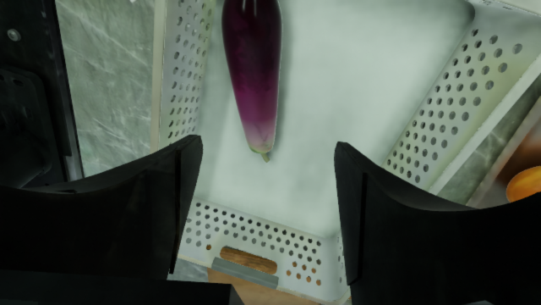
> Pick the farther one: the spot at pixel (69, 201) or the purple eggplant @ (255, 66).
the purple eggplant @ (255, 66)
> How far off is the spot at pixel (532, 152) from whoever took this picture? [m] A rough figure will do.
0.27 m
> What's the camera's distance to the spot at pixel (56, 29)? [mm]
300 mm
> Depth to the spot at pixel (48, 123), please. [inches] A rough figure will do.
13 in
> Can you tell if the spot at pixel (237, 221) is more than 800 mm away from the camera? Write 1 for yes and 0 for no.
0
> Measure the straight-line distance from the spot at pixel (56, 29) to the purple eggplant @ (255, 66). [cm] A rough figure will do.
22 cm
